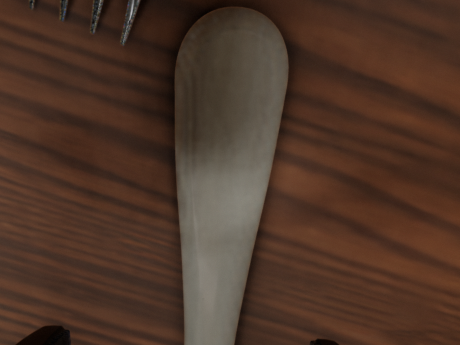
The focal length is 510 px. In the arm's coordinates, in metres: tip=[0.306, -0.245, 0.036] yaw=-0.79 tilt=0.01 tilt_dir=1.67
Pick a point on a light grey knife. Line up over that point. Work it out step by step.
Light grey knife: pixel (229, 139)
Going straight down, the gripper lands at: (190, 292)
Gap right in the image ≈ 0.006 m
Gap up in the image ≈ 0.038 m
Image right, in the arm's axes = (cos(yaw), sin(yaw)) = (cos(-0.79), sin(-0.79)) = (0.704, -0.710)
Image up, in the arm's axes = (-sin(yaw), cos(yaw)) = (0.710, 0.704)
Move = gap right × image right + gap up × image up = 0.006 × (0.704, -0.710) + 0.038 × (0.710, 0.704) = (0.031, 0.022) m
New position = tip + move = (0.306, -0.245) + (0.031, 0.022) = (0.337, -0.223) m
Distance to move = √(0.031² + 0.022²) = 0.038 m
Lined up to begin with (within 0.02 m)? 0.038 ≥ 0.02, so no
